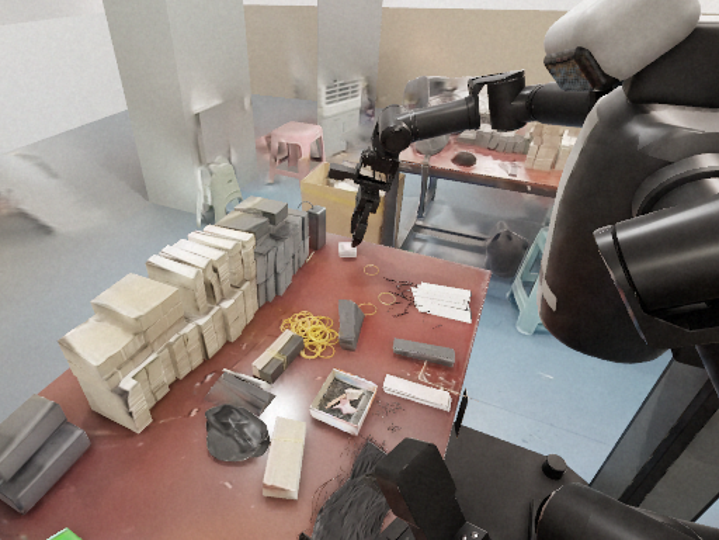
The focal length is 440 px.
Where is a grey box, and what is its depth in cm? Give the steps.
Pixel: (48, 414)
Opposite edges: (0, 423), (32, 454)
Span in the image = sqrt((32 - 0)^2 + (454 - 423)^2) = 45 px
Real span ≈ 7.6 cm
Distance = focal length * real span / span in the image = 440 * 7.6 / 45 = 74.3 cm
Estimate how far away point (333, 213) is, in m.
2.424
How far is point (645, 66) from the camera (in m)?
0.484
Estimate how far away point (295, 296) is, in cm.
115.7
